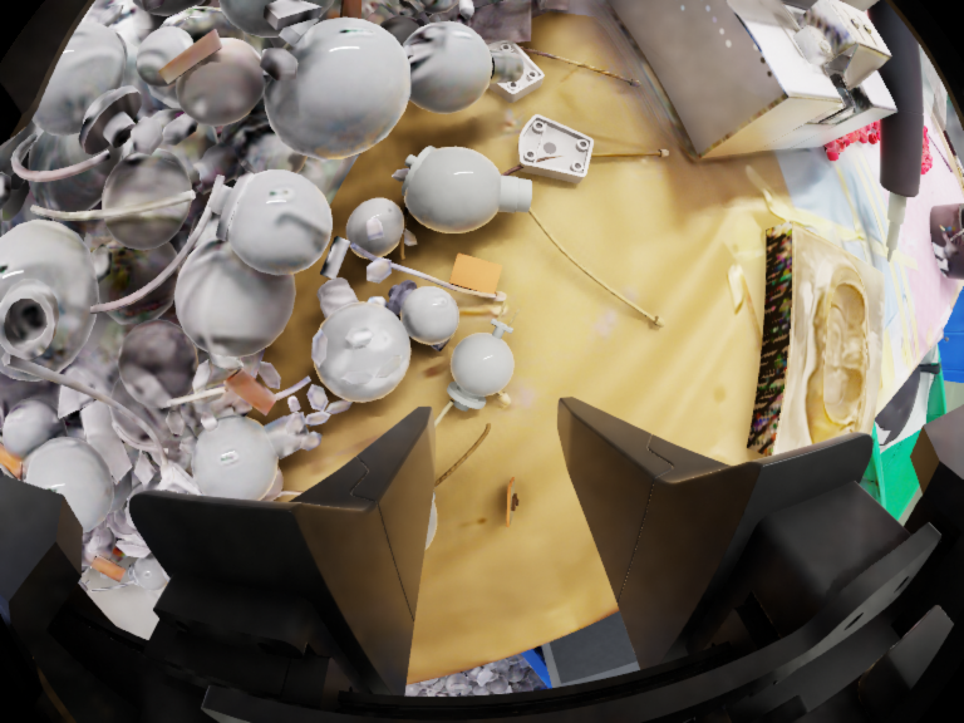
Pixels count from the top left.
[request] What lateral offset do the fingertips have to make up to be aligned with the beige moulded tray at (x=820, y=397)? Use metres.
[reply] Around 0.166 m to the right.
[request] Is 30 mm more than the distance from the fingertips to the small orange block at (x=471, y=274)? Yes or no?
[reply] No
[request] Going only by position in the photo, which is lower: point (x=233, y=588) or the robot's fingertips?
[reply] Point (x=233, y=588) is lower in the photo.
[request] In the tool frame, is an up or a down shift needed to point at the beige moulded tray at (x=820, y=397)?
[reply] Move down.
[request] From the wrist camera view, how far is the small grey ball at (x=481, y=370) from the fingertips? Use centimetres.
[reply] About 3.1 cm straight-line.
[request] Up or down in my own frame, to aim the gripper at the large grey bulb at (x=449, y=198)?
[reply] The gripper should go up.
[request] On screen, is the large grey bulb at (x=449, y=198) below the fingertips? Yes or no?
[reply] No.
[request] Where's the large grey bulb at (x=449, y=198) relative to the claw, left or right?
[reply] left
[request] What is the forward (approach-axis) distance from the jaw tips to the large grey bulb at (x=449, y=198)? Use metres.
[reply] Roughly 0.042 m ahead of the tips.
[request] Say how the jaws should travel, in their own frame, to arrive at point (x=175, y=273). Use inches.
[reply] Go 4.2 in to the left, 1.8 in up and 0.5 in forward.
